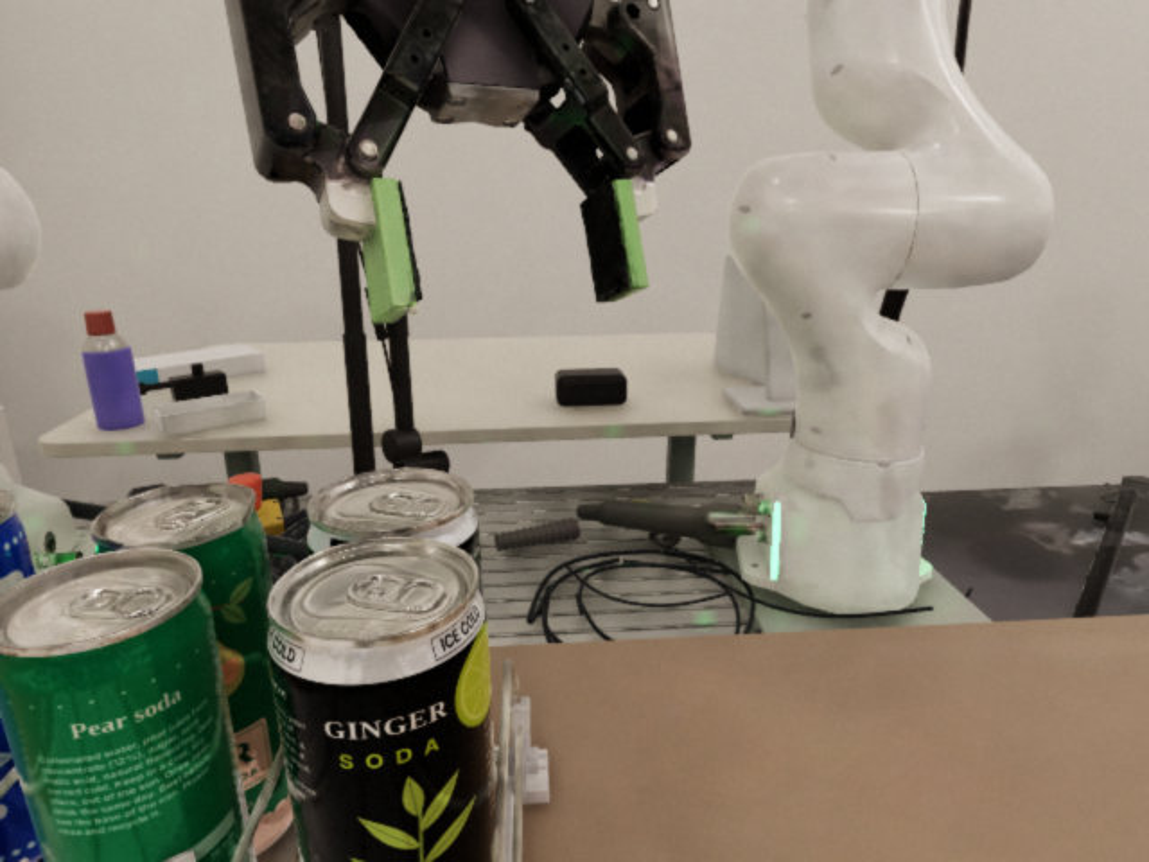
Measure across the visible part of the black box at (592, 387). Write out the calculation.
Actual span ~ 9.9 cm
Edges: (555, 387), (626, 387)
Span in pixels = 626 - 555 = 71 px
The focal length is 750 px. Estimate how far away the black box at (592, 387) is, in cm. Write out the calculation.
Distance from the camera = focal length * actual span / span in pixels = 750 * 9.9 / 71 = 104.6 cm
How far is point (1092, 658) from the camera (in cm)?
40.4
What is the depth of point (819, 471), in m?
0.650
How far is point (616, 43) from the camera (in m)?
0.258
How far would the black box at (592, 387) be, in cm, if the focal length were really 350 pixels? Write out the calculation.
Distance from the camera = focal length * actual span / span in pixels = 350 * 9.9 / 71 = 48.8 cm
